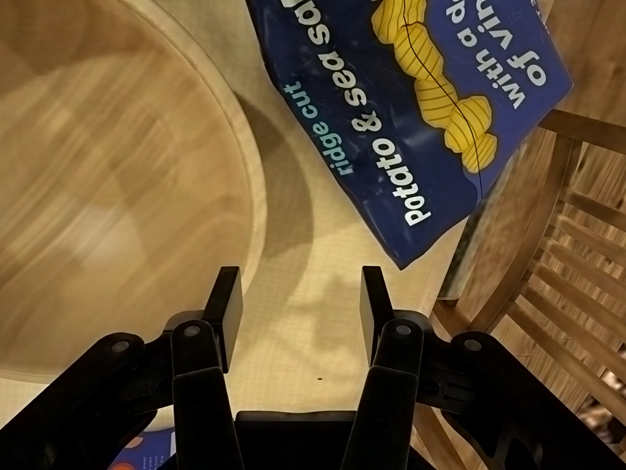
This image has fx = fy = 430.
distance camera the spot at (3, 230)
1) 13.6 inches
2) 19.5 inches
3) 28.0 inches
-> 1
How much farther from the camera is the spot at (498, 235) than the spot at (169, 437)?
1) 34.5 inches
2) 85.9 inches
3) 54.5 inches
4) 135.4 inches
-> 1
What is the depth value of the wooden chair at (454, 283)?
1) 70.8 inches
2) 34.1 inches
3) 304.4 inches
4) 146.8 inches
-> 2
